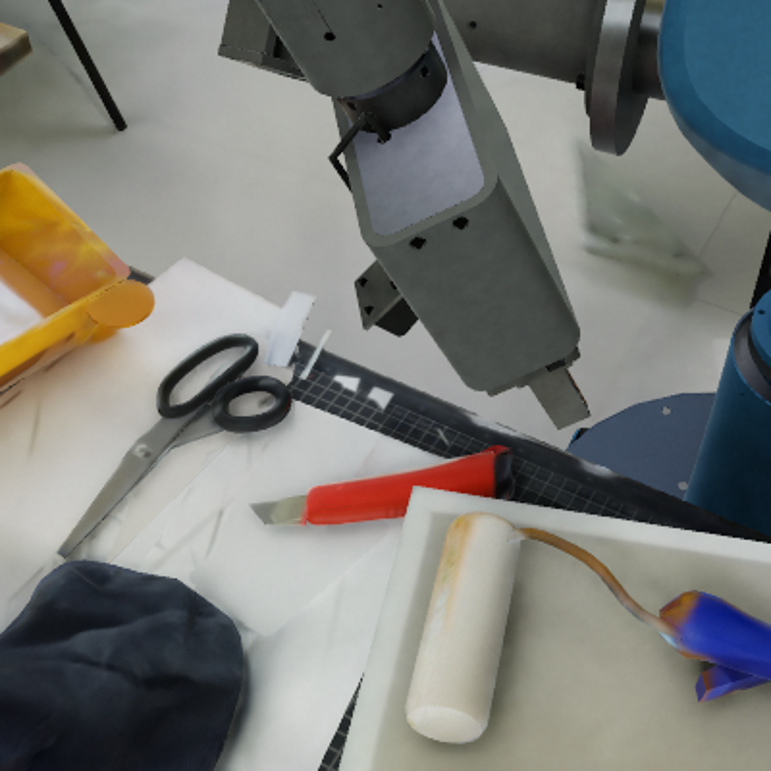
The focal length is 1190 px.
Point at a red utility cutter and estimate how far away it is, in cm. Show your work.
Location: (344, 496)
Edges: (256, 513), (514, 471)
Size in the image = √((514 - 256)² + (513 - 471)²) = 261 px
Actual size ≈ 16.4 cm
Depth = focal length · actual size / size in the image = 1190 · 16.4 / 261 = 74.8 cm
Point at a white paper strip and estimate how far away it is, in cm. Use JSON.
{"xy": [282, 326], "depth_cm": 85.5}
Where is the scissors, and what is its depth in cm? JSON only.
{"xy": [178, 423], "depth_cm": 78.8}
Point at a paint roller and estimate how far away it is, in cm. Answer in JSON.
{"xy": [683, 623], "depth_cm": 54.8}
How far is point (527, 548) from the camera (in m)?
0.613
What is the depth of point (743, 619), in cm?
55.4
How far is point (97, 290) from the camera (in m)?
0.799
